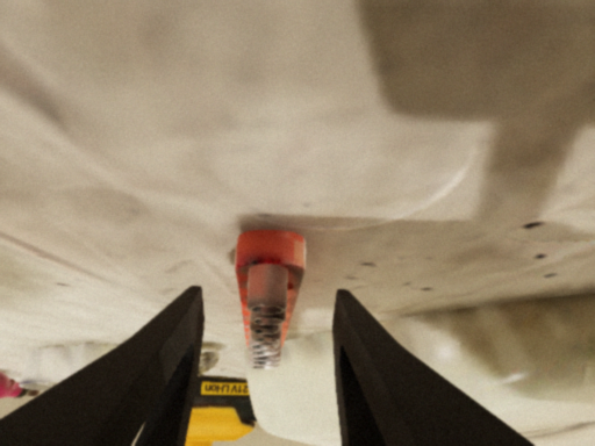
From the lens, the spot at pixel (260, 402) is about 25.1 cm away.
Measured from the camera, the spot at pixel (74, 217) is 10.2 cm away.
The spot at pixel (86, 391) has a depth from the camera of 6.3 cm.
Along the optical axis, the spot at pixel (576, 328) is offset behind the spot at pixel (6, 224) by 5.6 cm.
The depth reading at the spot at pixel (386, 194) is 9.5 cm.
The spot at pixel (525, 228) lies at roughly 11.2 cm from the camera.
